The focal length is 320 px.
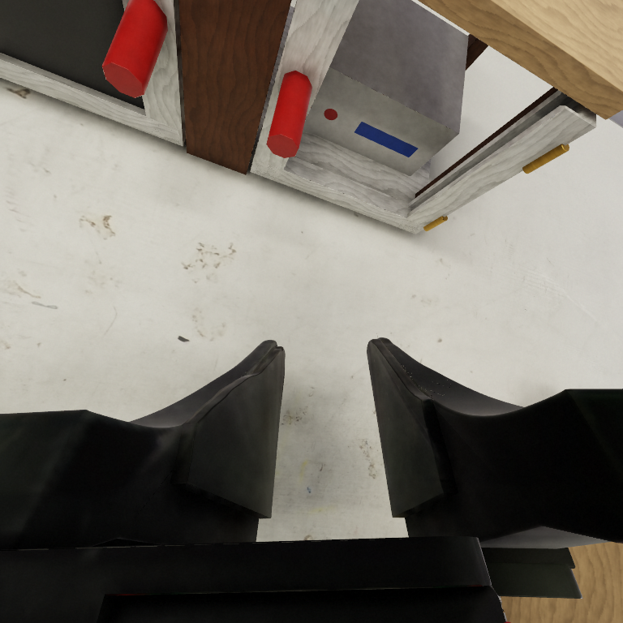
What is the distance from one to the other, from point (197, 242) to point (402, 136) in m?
0.170

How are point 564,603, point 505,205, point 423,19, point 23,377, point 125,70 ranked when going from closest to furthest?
1. point 125,70
2. point 23,377
3. point 564,603
4. point 423,19
5. point 505,205

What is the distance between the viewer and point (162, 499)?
5.0cm

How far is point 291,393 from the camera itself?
0.231 m

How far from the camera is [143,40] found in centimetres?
13.3

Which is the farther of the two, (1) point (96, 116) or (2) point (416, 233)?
(2) point (416, 233)

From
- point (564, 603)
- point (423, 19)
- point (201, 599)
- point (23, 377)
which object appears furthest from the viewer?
point (423, 19)

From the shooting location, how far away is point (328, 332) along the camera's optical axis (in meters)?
0.248

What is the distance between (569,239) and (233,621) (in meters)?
0.468

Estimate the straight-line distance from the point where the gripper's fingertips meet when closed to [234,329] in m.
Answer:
0.103

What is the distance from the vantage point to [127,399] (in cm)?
19.7

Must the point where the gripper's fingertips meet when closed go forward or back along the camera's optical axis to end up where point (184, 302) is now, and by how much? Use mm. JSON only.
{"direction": "forward", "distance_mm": 75}

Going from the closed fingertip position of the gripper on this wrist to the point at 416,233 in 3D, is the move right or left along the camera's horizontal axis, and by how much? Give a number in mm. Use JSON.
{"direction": "right", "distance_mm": 87}

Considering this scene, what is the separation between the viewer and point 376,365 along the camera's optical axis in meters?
0.128

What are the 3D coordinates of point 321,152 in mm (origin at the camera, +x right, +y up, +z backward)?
(8, 125, -251)

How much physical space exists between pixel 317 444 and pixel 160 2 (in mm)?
258

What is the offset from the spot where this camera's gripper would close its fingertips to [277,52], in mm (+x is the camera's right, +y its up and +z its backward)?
(-22, 131, -6)

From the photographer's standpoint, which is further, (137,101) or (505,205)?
(505,205)

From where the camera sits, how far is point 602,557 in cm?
19.5

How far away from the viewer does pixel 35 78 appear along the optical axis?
7.45 inches

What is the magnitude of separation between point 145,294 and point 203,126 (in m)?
0.113

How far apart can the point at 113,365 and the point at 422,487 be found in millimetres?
192

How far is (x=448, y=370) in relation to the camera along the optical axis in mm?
281

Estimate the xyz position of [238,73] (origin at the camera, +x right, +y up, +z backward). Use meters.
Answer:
(-0.037, 0.121, -0.162)

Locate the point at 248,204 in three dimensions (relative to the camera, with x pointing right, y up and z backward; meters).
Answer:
(-0.048, 0.082, -0.242)

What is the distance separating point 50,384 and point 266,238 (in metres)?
0.163

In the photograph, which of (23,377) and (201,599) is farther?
(23,377)
